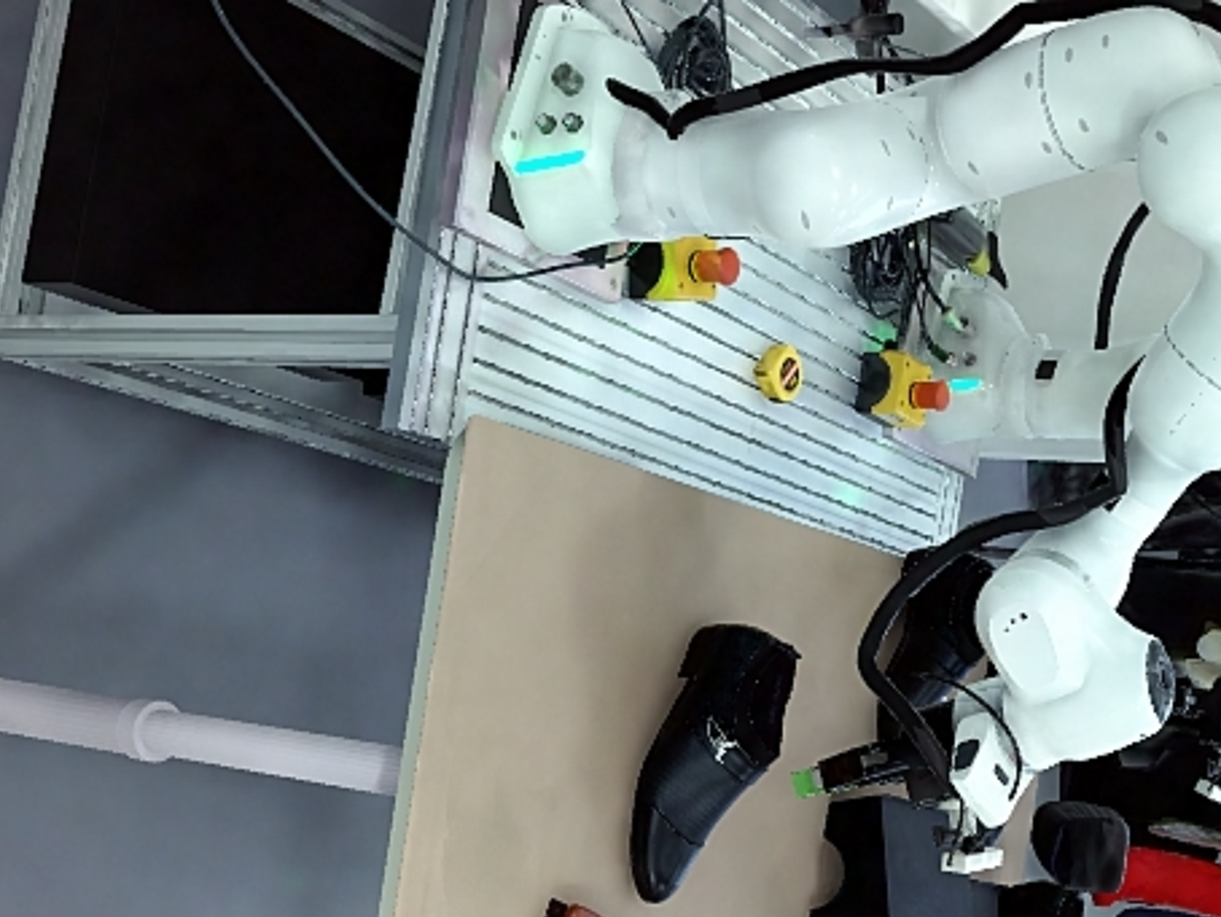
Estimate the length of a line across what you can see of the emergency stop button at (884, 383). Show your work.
Actual span ≈ 9.9 cm
Endpoints: (860, 365), (924, 413)
Span in pixels = sqrt((924 - 860)^2 + (413 - 365)^2) = 80 px
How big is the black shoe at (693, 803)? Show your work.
Actual span ≈ 27.4 cm
Endpoints: (655, 903), (761, 629)
Span in pixels = sqrt((761 - 655)^2 + (903 - 629)^2) = 294 px
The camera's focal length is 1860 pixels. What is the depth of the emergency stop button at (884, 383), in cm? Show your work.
Distance = focal length * actual span / span in pixels = 1860 * 9.9 / 80 = 230.2 cm
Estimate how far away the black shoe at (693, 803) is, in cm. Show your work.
Distance = focal length * actual span / span in pixels = 1860 * 27.4 / 294 = 173.3 cm
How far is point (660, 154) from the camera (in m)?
1.606
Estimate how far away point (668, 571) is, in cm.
174.7
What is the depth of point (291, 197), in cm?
217.3
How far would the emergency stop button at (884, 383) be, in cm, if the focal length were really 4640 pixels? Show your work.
Distance = focal length * actual span / span in pixels = 4640 * 9.9 / 80 = 574.2 cm
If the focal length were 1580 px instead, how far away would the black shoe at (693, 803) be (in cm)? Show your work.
Distance = focal length * actual span / span in pixels = 1580 * 27.4 / 294 = 147.3 cm
